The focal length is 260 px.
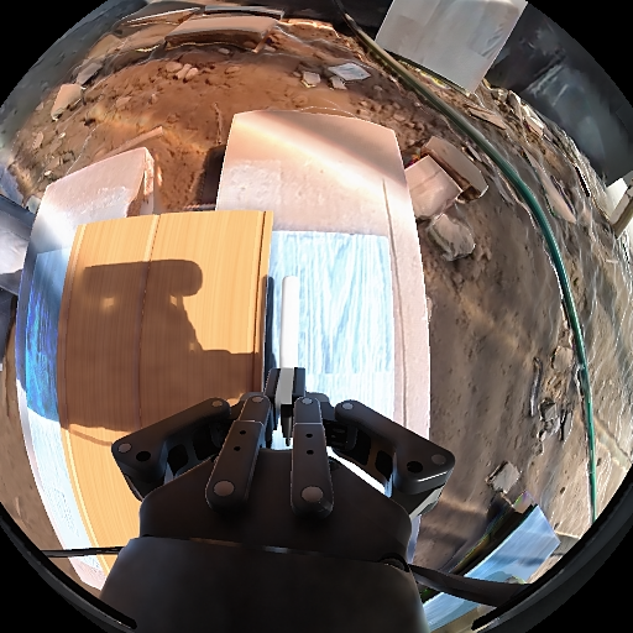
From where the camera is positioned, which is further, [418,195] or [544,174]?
[544,174]

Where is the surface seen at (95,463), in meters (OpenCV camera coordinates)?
(-0.206, 0.136, 0.154)

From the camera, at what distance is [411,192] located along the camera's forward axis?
0.311 meters

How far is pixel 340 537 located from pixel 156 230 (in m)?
0.242

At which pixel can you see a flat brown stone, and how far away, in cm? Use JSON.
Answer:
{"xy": [471, 183], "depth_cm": 30.1}

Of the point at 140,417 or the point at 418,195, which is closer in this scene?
the point at 140,417

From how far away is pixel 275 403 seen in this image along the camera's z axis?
4.88 inches

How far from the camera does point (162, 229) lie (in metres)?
0.190

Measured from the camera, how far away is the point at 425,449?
0.081 metres

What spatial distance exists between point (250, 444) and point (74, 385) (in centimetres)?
21.7

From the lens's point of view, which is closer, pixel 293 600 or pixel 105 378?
pixel 293 600

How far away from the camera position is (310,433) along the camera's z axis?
0.289 ft

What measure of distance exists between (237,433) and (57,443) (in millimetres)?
271

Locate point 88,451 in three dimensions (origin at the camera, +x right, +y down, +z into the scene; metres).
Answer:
(-0.213, 0.127, 0.154)

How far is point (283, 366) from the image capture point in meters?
0.157

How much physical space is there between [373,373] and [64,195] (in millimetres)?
433

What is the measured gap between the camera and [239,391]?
181 mm

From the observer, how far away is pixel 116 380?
0.169 m
